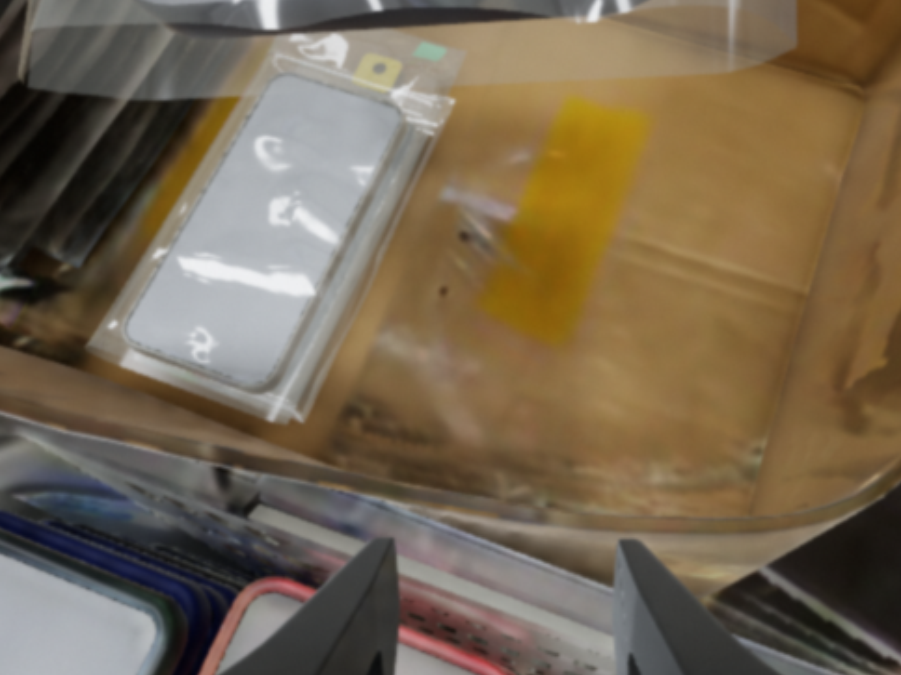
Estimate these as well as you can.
Input: Give the sideways, vertical and forward/back distances from the fingertips to the spot at pixel [764, 82]. Report lengths in cm. Format: JSON Positive means right and down and forward.
Output: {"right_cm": 13.5, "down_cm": -1.0, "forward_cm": 36.7}
Input: Please give the horizontal and the vertical move that line up the jaws with the spot at pixel [133, 608]. Report lengths in cm. Format: JSON Count right and down as positive.
Output: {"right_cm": -9.6, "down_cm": 7.5}
Input: How far apart are the fingertips and the clear package seen at [270, 173] in cm? Format: JSON
Output: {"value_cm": 31.3}
Input: how far ahead of the gripper tips is the spot at pixel [133, 608] along its axis
Report lengths in cm. Format: JSON
Output: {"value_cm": 7.1}
